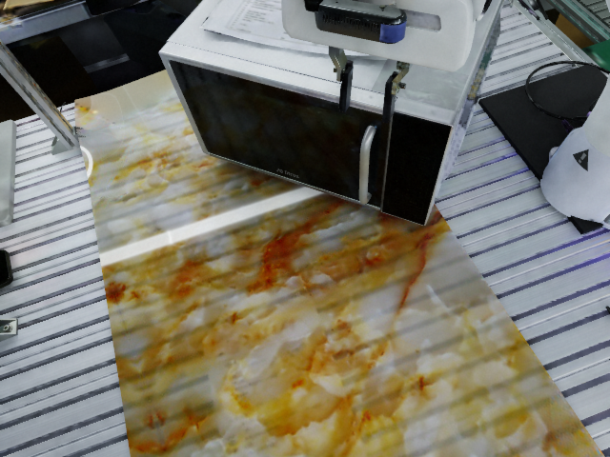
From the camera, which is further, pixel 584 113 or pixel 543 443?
pixel 584 113

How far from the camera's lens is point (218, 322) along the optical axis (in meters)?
0.72

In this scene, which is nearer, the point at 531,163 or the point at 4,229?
the point at 531,163

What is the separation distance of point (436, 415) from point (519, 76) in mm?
720

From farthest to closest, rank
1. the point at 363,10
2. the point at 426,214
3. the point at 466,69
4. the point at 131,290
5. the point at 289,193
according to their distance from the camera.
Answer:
the point at 289,193
the point at 131,290
the point at 426,214
the point at 466,69
the point at 363,10

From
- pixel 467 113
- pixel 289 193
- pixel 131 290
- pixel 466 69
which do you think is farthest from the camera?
pixel 289 193

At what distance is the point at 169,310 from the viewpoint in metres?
0.74

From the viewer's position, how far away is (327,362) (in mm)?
671

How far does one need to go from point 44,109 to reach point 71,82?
1045 mm

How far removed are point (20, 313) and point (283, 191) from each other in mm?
515

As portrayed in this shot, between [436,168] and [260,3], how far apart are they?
0.37 meters

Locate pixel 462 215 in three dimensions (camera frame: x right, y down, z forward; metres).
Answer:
(0.280, -0.023, 0.777)

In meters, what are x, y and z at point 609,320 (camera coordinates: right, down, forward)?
(0.459, 0.139, 0.660)

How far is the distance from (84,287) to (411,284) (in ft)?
1.88

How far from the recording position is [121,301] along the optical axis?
76.0 cm

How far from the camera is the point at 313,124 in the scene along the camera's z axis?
645 mm

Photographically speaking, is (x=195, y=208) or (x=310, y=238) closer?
(x=310, y=238)

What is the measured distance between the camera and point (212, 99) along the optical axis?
2.305 ft

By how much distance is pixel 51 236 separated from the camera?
85.0 cm

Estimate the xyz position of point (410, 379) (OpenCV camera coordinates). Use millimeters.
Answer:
(155, 223, 646)

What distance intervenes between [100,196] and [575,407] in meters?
0.89

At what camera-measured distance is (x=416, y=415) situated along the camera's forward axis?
620mm

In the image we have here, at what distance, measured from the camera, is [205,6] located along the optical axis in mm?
705
